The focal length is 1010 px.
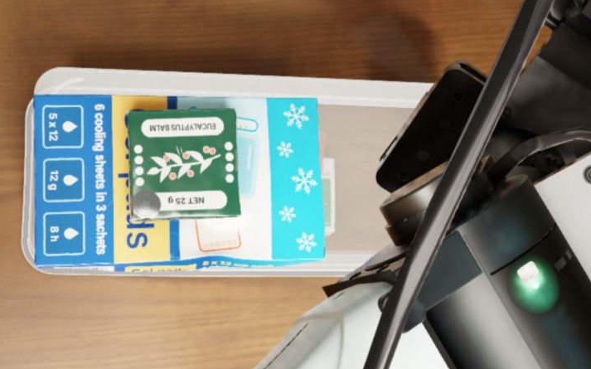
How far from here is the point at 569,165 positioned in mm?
332

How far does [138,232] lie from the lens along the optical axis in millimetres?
590

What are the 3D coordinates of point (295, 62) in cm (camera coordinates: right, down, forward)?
(0.0, -9.1, 75.2)

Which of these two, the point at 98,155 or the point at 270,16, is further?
the point at 270,16

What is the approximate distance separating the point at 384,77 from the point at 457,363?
19.37 inches

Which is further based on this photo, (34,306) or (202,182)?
(34,306)

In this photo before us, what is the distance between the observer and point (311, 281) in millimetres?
732

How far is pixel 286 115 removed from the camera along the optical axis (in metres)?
0.612

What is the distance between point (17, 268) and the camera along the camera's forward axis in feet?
2.274

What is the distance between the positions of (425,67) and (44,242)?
33.4 centimetres

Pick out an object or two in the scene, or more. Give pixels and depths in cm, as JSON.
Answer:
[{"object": "dark green small box", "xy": [169, 180], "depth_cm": 56.7}]

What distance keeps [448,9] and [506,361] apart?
53.4cm

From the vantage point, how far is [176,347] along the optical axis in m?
0.707

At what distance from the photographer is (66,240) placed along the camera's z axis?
0.580m

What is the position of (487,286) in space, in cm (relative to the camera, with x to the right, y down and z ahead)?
(5.4, 2.9, 28.4)

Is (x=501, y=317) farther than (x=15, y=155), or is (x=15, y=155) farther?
(x=15, y=155)

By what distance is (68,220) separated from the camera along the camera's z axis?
581 mm

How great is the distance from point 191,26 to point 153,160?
202 mm
